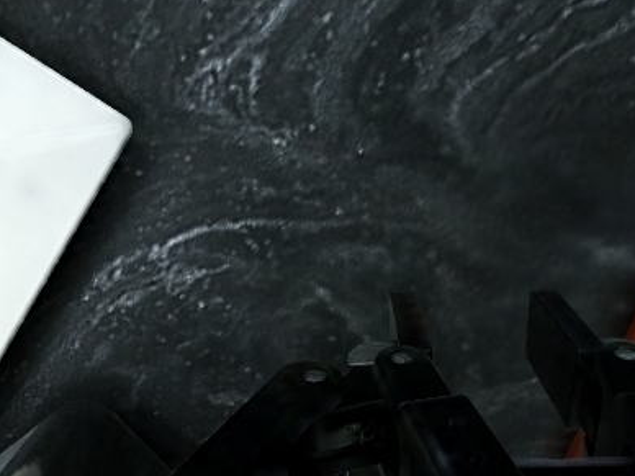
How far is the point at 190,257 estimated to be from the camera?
215 millimetres

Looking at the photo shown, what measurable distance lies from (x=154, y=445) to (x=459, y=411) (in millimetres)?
178

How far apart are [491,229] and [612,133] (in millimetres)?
53

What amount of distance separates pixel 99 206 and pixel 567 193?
0.17 metres

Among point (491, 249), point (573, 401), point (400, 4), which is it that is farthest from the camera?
point (491, 249)

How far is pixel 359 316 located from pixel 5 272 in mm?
125

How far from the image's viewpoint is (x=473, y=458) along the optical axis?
83 millimetres

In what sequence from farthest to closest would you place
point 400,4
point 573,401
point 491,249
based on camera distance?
point 491,249 → point 400,4 → point 573,401

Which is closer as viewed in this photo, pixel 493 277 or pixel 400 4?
pixel 400 4

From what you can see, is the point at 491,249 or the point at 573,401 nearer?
the point at 573,401

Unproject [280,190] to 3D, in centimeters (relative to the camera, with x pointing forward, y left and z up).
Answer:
(20.9, 1.3, 1.7)

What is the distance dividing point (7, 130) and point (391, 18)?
0.13 m

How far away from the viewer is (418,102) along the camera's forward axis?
0.660 ft

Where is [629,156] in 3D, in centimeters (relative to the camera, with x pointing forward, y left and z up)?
(20.6, -11.2, 2.9)

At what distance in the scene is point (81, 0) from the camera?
0.19 metres

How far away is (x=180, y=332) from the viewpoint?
22.3 centimetres

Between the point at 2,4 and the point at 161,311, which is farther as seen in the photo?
the point at 161,311

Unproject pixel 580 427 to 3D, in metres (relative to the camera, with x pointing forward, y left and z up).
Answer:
(0.131, -0.061, -0.044)

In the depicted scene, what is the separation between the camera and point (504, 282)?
8.59 inches

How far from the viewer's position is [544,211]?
21.1cm

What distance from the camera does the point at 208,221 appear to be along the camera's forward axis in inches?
8.34

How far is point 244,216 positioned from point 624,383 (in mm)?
139

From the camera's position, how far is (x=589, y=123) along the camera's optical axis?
203 millimetres
